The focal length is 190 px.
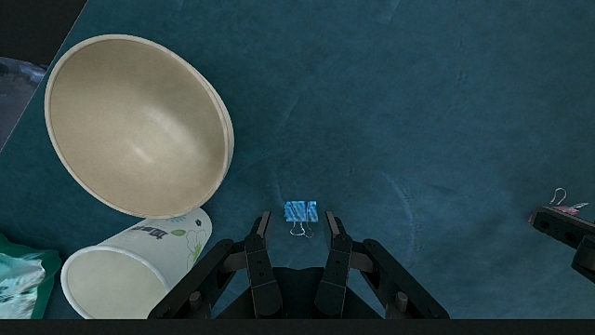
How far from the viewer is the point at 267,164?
7.16 inches

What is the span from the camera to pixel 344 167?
0.181 metres

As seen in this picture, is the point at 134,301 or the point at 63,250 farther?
the point at 63,250

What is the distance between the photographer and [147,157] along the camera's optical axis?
0.164 metres

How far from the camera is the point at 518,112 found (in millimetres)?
165

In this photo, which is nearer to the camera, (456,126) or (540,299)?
(456,126)

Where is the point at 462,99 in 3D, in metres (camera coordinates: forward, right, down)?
(0.163, 0.144, -0.059)

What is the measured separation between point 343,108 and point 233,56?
0.103 meters

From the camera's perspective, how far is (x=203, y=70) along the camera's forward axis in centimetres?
16.0

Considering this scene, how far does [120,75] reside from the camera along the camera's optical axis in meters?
0.133

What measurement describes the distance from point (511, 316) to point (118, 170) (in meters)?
0.449

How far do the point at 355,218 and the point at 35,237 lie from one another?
1.171 ft

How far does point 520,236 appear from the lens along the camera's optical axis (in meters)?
0.198

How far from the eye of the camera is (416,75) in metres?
0.158

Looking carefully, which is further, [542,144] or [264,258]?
[542,144]

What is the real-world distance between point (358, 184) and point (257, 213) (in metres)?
0.107

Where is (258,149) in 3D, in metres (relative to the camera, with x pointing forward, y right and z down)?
(0.178, -0.037, -0.017)

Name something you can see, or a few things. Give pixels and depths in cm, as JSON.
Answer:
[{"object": "blue binder clip", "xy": [289, 211], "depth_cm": 18.7}, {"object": "beige bowl", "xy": [116, 119], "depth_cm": 14.9}]
